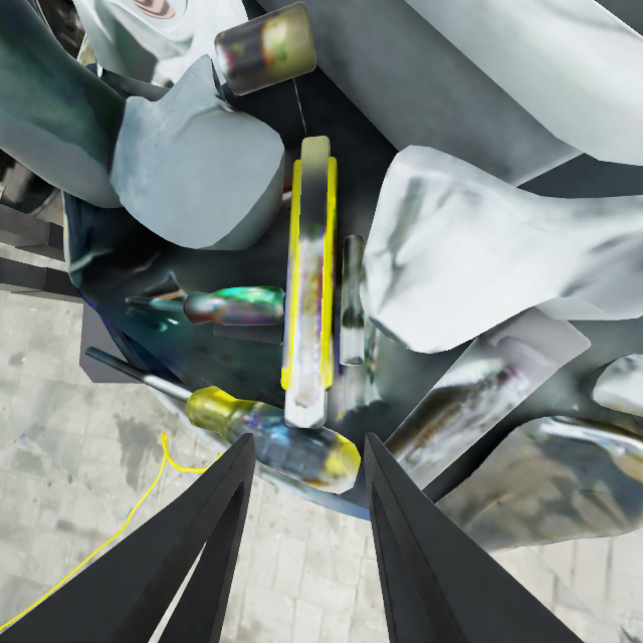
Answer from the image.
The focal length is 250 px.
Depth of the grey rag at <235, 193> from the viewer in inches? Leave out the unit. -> 5.0
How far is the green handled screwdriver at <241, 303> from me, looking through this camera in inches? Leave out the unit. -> 5.7
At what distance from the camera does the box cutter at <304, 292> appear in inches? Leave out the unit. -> 5.3
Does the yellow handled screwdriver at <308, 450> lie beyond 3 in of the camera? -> Yes.
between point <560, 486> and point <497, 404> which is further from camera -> point <560, 486>
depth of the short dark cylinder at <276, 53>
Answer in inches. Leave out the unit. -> 4.7
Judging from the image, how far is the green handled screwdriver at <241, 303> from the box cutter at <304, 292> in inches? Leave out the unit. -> 1.5
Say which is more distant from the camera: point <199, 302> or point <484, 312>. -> point <199, 302>
